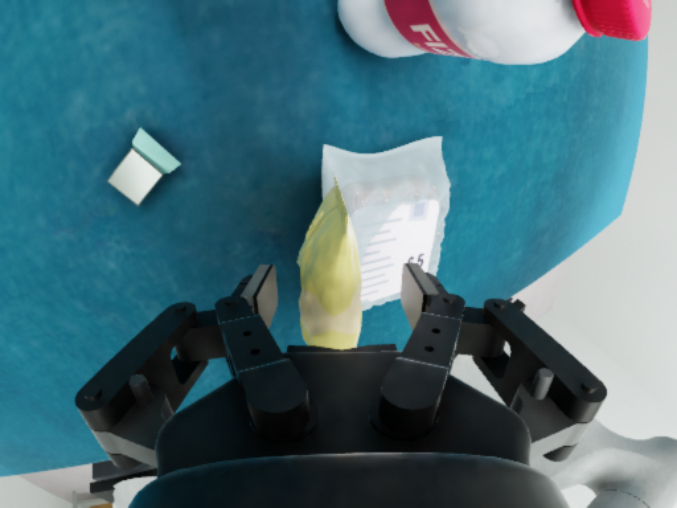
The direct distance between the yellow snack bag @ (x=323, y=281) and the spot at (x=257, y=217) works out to 8.6 cm.
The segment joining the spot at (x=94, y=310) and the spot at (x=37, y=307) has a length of 4.7 cm.
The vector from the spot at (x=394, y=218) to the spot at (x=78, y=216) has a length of 19.1 cm.
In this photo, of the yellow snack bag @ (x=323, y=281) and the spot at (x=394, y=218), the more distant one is the spot at (x=394, y=218).
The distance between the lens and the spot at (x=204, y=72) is 13.6 cm.
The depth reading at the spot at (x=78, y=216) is 14.0 cm.
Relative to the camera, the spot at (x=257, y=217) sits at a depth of 19.2 cm.
